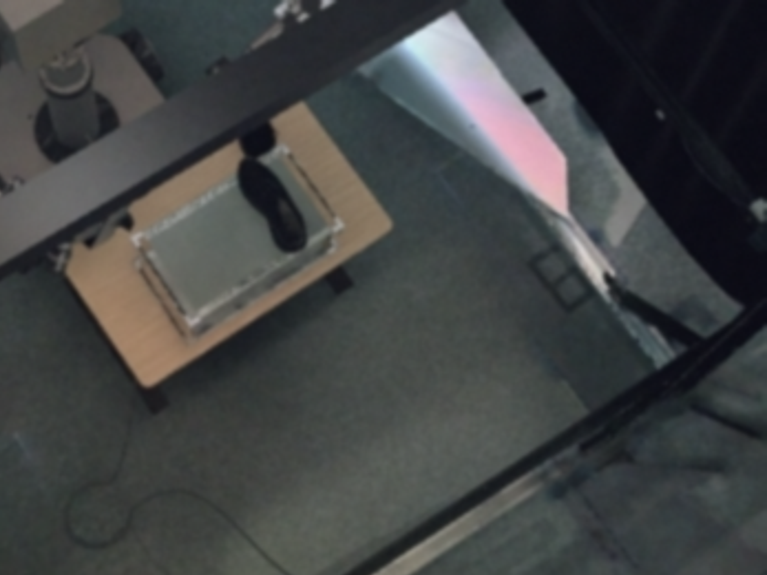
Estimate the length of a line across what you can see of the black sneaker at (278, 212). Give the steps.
True size ≈ 27.4 cm
Edge pixels: (243, 159), (302, 249)
Apparent size = √((302 − 243)² + (249 − 159)²) = 108 px
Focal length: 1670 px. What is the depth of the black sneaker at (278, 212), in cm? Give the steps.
Depth = focal length × true size ÷ apparent size = 1670 × 27.4 ÷ 108 = 423.7 cm
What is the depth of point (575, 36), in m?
4.931
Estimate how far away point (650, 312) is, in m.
4.848
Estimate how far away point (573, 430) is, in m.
4.091
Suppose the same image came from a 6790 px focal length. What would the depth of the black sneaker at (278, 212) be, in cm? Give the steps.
Depth = focal length × true size ÷ apparent size = 6790 × 27.4 ÷ 108 = 1722.6 cm
